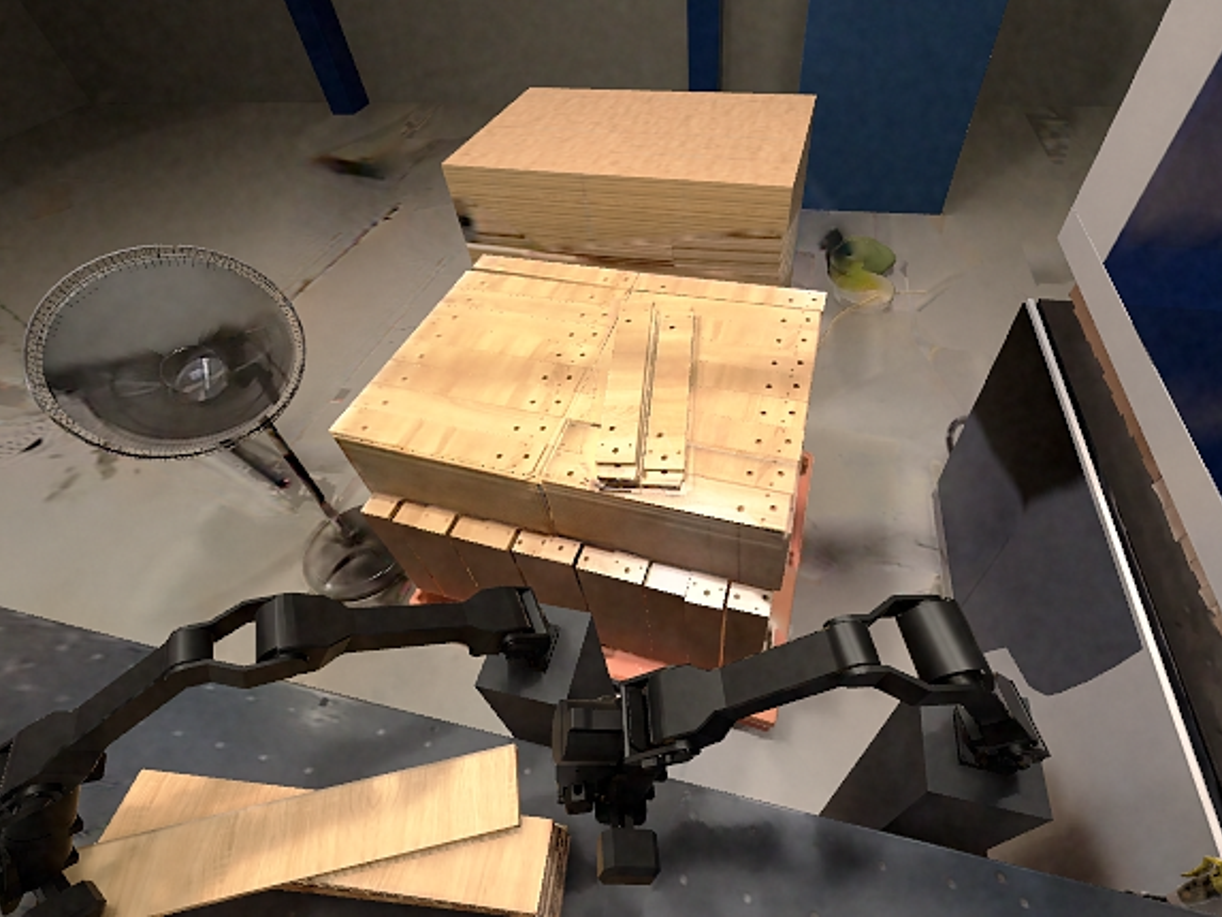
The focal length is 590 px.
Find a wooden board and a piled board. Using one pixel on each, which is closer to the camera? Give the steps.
Wooden board: pixel (395, 830), depth ~ 71.7 cm
Piled board: pixel (581, 331), depth ~ 168.0 cm
Depths: 71.7 < 168.0
Closer: wooden board
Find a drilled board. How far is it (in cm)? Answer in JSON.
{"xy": [628, 359], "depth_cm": 149.4}
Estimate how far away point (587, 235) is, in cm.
208.8
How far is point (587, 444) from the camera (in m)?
1.413
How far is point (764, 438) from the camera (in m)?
1.362
